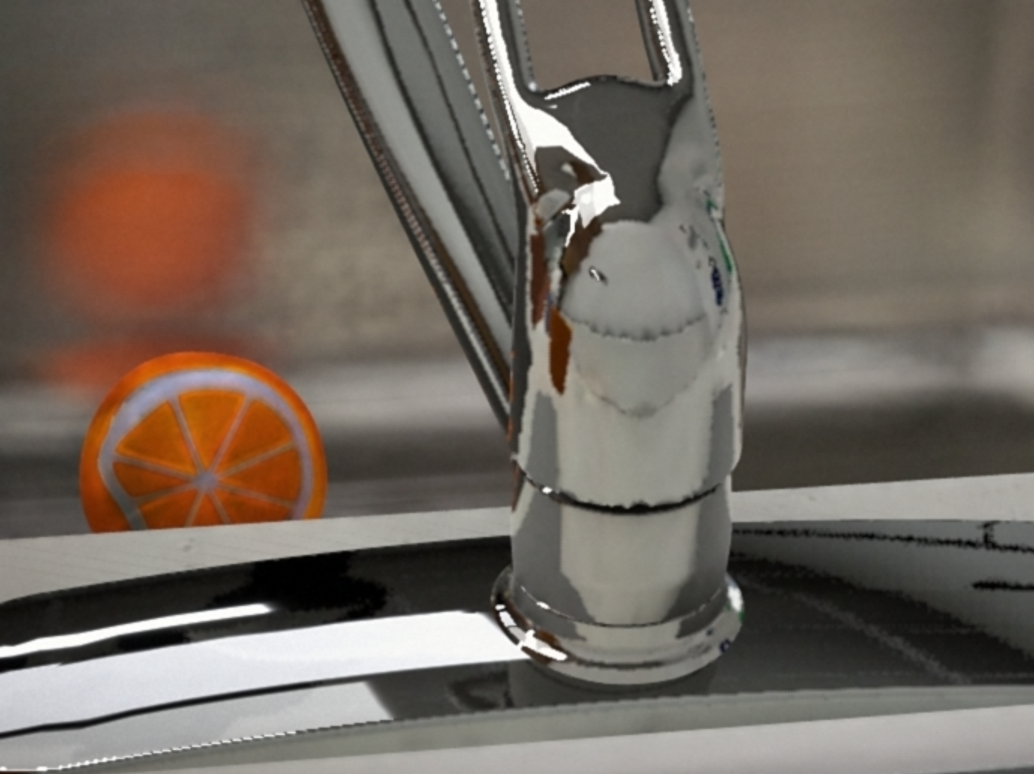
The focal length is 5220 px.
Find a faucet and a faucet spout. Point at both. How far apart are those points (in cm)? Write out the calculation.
Faucet: pixel (652, 431), depth ≈ 88.4 cm
Faucet spout: pixel (420, 120), depth ≈ 94.0 cm
Gap in the image plane ≈ 6.9 cm
Depth gap = 94.0 - 88.4 = 5.6 cm
Distance = √(gap in the image plane² + depth gap²) = √(6.9² + 5.6²) = 8.9 cm
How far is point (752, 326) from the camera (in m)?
1.295
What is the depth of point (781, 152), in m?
1.273
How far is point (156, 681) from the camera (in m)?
0.904
